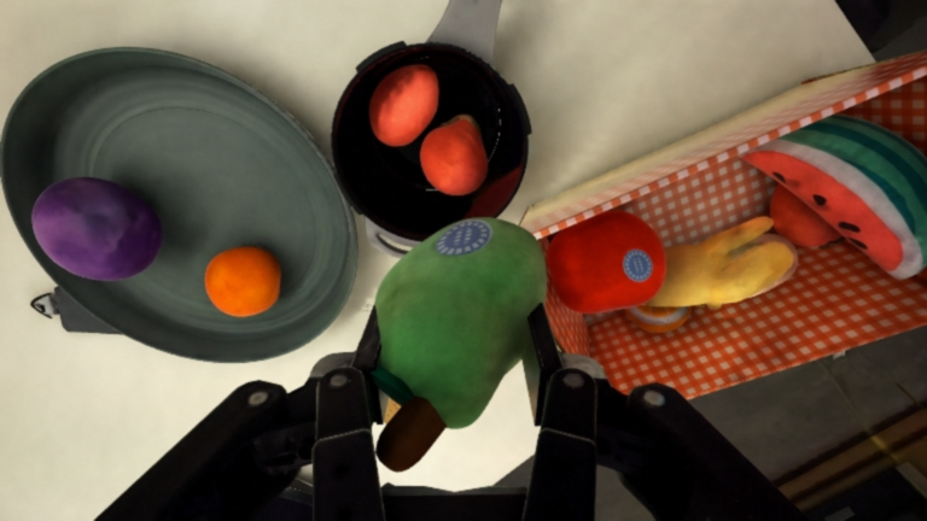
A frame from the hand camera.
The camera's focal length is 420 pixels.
Judging by the image, how wide do you think the pink red plush toy seen at (x=412, y=112) is? Report lengths in inches. Leave out the unit. 1.7
Quick one: depth of the purple plush toy seen at (x=64, y=217)? Report lengths in inches. Leave out the unit. 10.4
Distance from camera: which is greater, the pink red plush toy seen at (x=412, y=112) or the orange plush toy seen at (x=242, y=290)? orange plush toy
